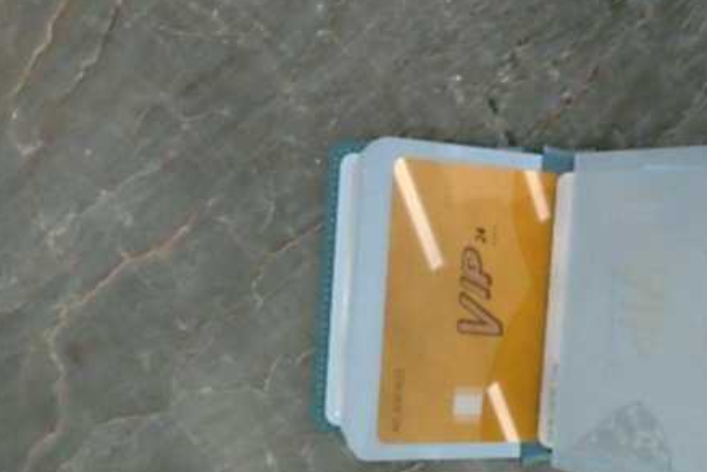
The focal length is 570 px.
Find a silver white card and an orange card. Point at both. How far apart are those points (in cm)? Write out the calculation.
Silver white card: pixel (549, 398), depth ≈ 17.8 cm
Orange card: pixel (441, 254), depth ≈ 17.2 cm
Difference across the image ≈ 5.6 cm
Depth difference = 17.8 - 17.2 = 0.6 cm
Distance = sqrt(difference across the image^2 + depth difference^2) = sqrt(5.6^2 + 0.6^2) = 5.6 cm
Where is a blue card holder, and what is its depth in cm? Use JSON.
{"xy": [664, 333], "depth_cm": 15.6}
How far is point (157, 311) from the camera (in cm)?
22.1
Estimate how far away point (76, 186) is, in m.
0.226
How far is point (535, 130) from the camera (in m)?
0.194
